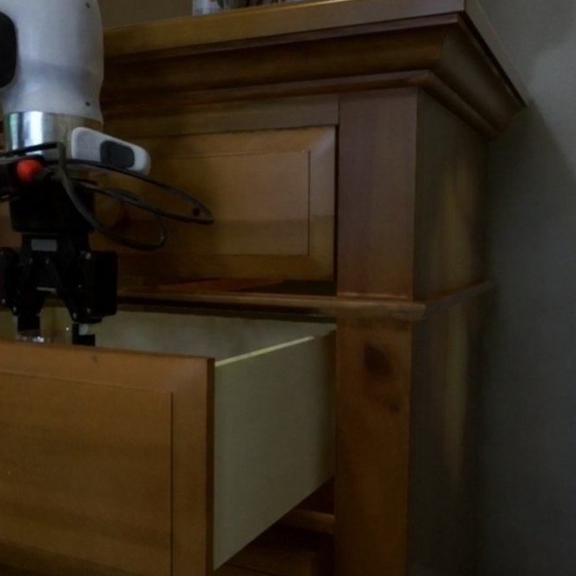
Query: Can you measure the spot at (145, 297) to the spot at (509, 362)? Give it in cm. Roughly is fine. Format: JSON
Result: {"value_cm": 60}
Query: the depth at the spot at (519, 148)? Give it in cm. Roughly is fine. Format: JSON
Result: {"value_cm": 107}
Query: Tell me which of the spot at (10, 56) and the spot at (502, 23) sits nearer to the lens. Format: JSON
Result: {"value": "spot at (10, 56)"}
Query: How far into the scene is the spot at (145, 297), counting from the camera? Give it in cm. Roughly is fine. Format: JSON
Result: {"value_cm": 78}
Query: Depth of the spot at (573, 259) from the viewer? Give it in cm. Roughly is fine. Format: JSON
Result: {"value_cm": 104}
Query: Out of the spot at (358, 107) and the spot at (509, 362), which one is the farther away? Format: JSON
Result: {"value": "spot at (509, 362)"}
Query: Estimate the true distance between the spot at (10, 56) and the spot at (502, 23). Give it in cm. Roughly is fine. Format: JSON
Result: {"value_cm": 75}
